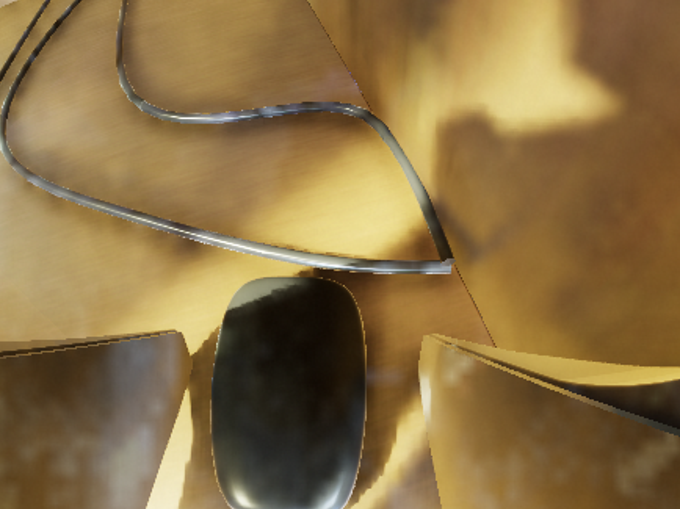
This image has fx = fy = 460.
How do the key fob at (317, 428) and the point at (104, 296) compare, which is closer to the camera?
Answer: The key fob at (317, 428), I think.
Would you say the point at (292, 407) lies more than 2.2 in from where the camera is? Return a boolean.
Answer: True
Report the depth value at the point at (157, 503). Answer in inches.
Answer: 3.5 in.
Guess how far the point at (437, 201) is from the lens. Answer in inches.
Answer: Somewhere near 4.6 in.
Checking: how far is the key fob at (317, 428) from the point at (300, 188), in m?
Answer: approx 0.070 m
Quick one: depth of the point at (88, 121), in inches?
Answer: About 5.9 in.
